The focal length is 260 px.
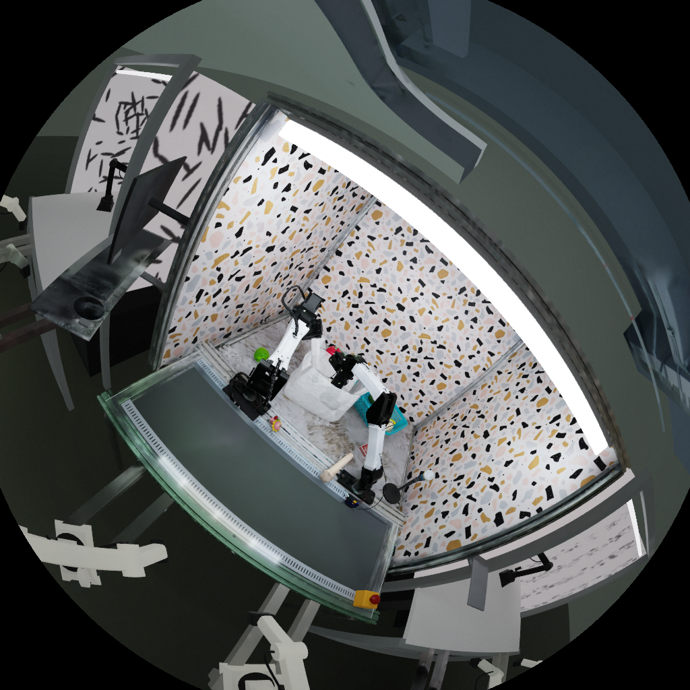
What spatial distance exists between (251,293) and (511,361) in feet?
4.853

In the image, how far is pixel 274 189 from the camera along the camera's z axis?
0.679 m

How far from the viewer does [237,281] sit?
93.6 cm

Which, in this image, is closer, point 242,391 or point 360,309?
point 242,391

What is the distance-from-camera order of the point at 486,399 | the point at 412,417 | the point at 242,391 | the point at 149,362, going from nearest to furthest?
the point at 149,362 < the point at 242,391 < the point at 486,399 < the point at 412,417

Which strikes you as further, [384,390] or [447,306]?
[447,306]

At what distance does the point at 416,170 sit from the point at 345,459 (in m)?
1.063

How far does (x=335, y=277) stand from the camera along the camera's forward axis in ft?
5.063

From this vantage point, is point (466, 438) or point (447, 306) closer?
point (466, 438)

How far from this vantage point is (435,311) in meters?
1.435

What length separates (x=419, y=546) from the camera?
2.607 feet

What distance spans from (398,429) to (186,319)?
1147 mm

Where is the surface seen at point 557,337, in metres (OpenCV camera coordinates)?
(0.378, -0.013, 0.348)

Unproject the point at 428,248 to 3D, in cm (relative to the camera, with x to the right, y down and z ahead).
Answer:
(47.1, -53.9, 132.4)

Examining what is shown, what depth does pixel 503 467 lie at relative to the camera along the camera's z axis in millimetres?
818

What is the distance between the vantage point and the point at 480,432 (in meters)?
1.129

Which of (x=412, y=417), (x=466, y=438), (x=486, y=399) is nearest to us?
(x=466, y=438)

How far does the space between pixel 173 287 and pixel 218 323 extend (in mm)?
455

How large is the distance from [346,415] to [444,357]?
0.695m

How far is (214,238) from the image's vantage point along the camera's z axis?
63.5 cm

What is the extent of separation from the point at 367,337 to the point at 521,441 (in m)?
1.072

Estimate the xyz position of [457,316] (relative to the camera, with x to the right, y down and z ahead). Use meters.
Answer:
(0.660, -0.168, 1.400)

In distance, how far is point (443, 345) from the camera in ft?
4.865
